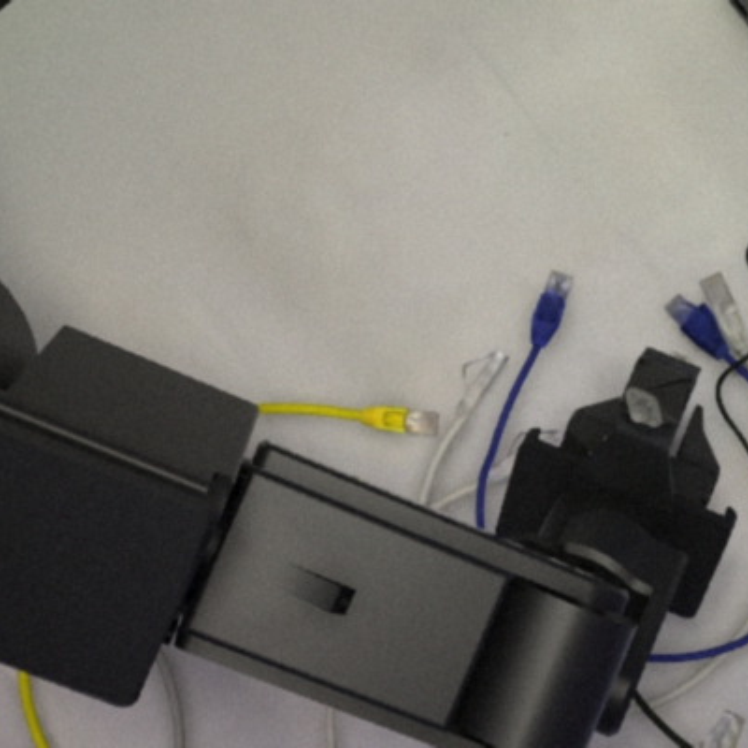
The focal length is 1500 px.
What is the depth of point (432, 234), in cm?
79.0
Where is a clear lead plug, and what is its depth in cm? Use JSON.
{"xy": [485, 384], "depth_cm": 76.7}
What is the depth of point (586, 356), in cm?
77.8
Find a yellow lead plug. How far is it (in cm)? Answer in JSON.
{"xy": [399, 421], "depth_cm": 76.7}
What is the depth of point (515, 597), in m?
0.549
